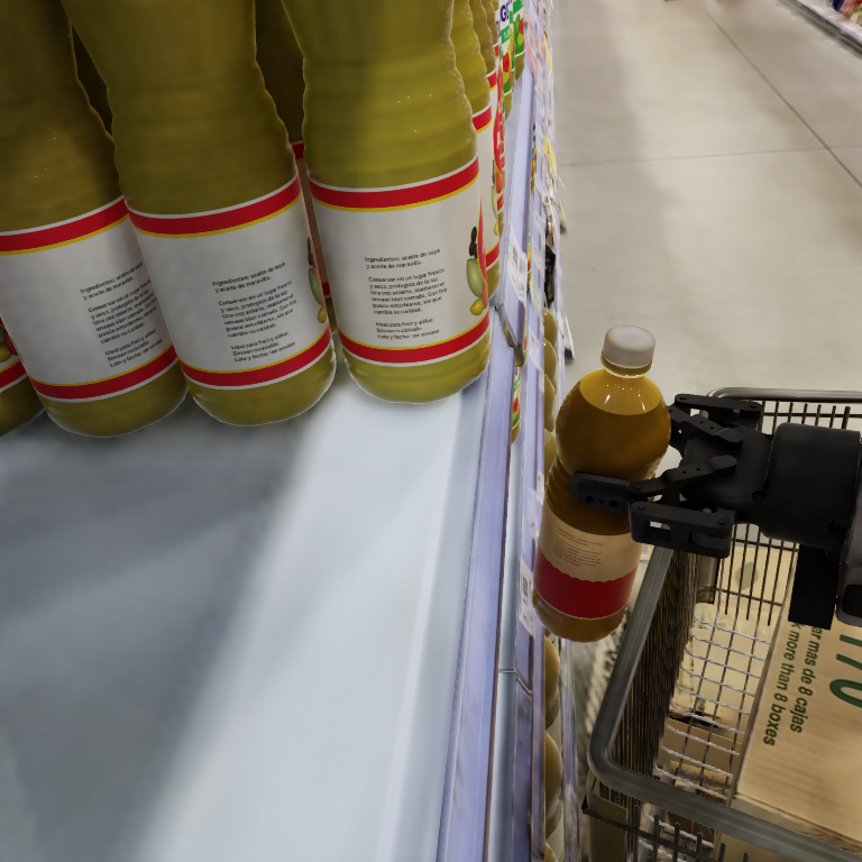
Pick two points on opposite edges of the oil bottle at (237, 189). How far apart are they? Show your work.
True size ≈ 7.6 cm
Edges: (131, 223), (298, 170)
Size in pixels = √((298 - 131)² + (223 - 170)²) = 175 px
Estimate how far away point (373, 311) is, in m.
0.370
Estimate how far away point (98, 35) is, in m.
0.301
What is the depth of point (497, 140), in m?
0.507
